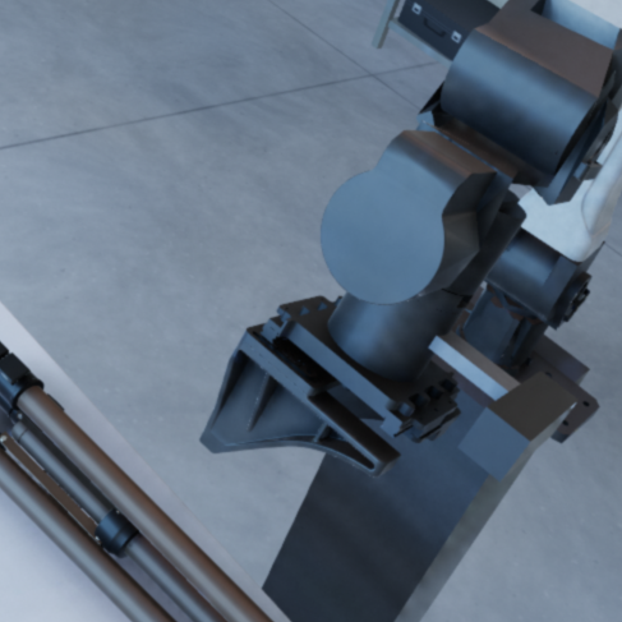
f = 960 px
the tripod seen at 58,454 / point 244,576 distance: 0.15 metres
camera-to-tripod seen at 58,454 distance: 0.64 metres
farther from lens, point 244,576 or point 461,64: point 244,576
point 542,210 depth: 0.71 metres
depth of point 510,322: 0.78 metres
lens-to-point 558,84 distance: 0.42 metres
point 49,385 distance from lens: 0.74 metres
